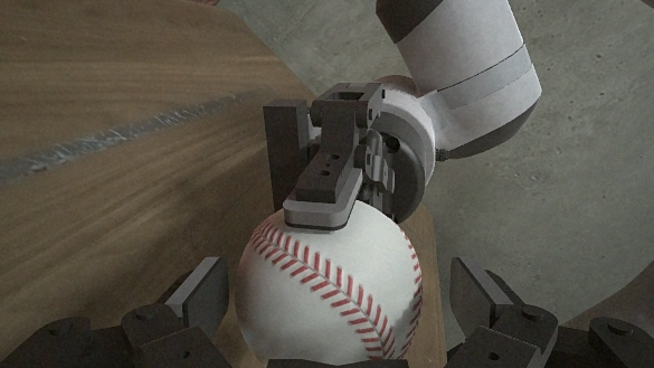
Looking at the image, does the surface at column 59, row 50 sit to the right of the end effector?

no

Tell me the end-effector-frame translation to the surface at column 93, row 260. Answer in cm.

left 16.9 centimeters; down 3.8 centimeters; forward 10.1 centimeters

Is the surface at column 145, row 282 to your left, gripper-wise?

yes

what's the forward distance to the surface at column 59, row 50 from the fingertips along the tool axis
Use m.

0.247 meters

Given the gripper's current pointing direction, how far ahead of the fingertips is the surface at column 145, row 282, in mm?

115 millimeters

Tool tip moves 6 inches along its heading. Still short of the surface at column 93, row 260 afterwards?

no

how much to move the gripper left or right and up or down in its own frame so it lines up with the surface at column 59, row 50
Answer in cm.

left 28.2 centimeters; up 12.1 centimeters

